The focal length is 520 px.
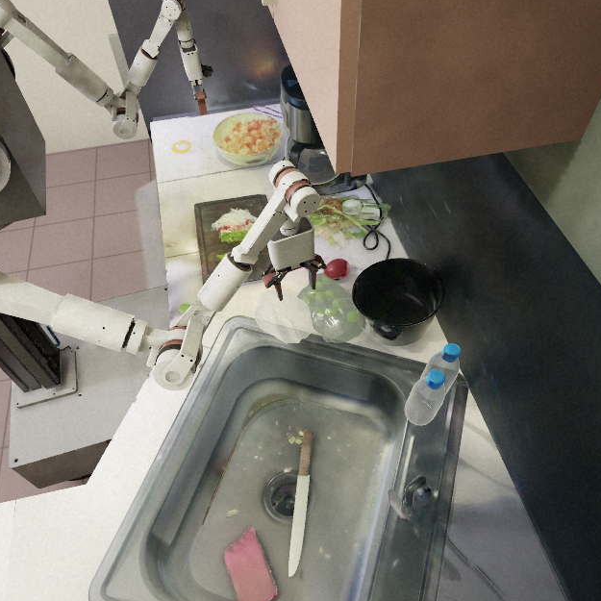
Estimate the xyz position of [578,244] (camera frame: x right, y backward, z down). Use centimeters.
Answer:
(36.4, -67.6, -7.3)

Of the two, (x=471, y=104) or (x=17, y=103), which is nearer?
(x=471, y=104)

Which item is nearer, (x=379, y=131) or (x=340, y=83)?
(x=340, y=83)

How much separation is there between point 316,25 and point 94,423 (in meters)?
1.415

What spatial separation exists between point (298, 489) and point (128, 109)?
1114mm

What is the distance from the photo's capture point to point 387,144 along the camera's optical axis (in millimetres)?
576

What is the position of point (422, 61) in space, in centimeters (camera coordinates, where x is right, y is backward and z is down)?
(12.0, -50.6, -23.5)

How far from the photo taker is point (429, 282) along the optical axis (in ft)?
3.925

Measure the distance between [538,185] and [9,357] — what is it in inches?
57.48

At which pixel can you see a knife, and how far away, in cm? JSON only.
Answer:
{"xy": [299, 527], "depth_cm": 109.6}

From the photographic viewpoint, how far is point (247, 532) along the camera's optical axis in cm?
108.6

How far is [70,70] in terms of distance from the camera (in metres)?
1.338

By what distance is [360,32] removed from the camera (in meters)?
0.471

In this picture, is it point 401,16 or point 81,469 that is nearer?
point 401,16

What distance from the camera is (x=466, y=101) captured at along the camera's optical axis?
55.4 cm

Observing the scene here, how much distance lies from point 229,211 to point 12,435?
964mm

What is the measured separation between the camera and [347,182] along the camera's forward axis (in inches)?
58.46

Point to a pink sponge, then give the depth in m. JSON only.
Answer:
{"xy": [249, 575], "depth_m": 1.036}

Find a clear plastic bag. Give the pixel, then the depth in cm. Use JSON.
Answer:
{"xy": [289, 321], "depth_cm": 116.0}

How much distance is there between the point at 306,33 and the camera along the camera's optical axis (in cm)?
61.2

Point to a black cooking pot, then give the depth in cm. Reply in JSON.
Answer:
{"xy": [401, 308], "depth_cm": 124.8}
